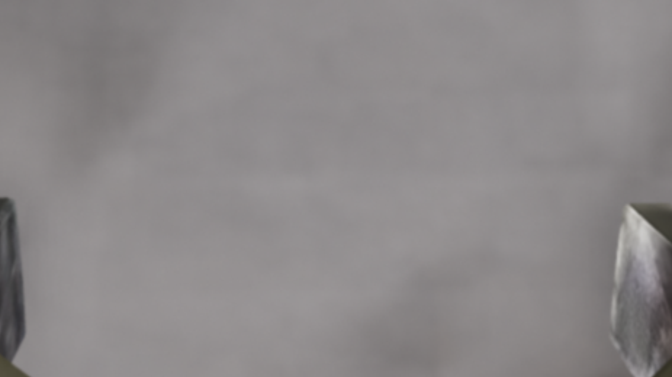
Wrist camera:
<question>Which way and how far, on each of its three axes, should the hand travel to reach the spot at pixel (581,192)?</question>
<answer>0.044 metres right, 0.004 metres up, 0.011 metres forward</answer>
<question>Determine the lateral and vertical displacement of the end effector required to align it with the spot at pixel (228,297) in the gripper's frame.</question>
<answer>0.015 metres left, 0.016 metres down</answer>
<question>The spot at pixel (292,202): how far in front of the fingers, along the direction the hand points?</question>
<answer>0.012 metres</answer>
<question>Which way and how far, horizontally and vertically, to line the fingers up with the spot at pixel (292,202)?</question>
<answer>0.004 metres left, 0.002 metres up</answer>
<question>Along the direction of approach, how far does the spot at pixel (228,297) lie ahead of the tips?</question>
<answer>0.012 metres</answer>
